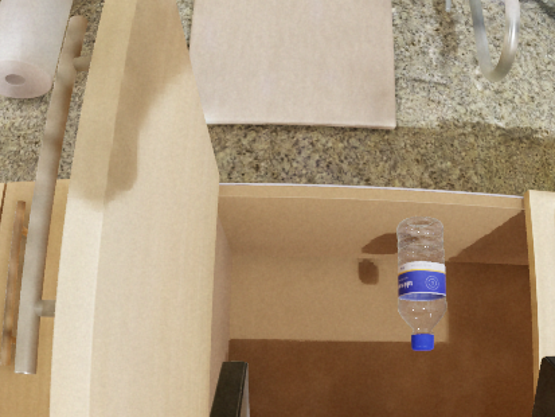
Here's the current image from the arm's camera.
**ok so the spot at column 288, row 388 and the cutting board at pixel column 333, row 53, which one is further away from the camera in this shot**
the cutting board at pixel column 333, row 53

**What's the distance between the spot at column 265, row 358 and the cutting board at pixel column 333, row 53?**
593mm

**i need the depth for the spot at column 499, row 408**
901mm

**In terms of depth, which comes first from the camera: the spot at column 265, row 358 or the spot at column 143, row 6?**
the spot at column 143, row 6

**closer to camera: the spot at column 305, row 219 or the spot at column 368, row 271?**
the spot at column 305, row 219

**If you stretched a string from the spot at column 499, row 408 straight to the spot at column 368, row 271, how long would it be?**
341mm

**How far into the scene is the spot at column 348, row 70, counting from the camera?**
1073mm

